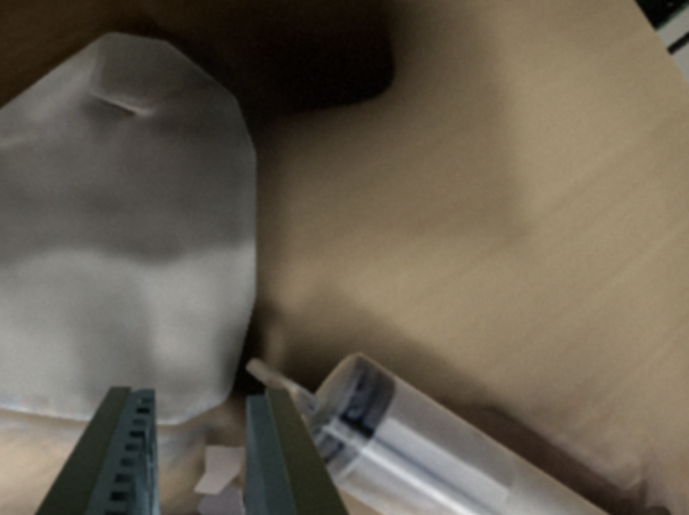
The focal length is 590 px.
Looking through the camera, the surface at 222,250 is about 4 in away.
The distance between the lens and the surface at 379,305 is 5 in.
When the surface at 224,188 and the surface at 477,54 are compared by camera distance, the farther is the surface at 477,54.
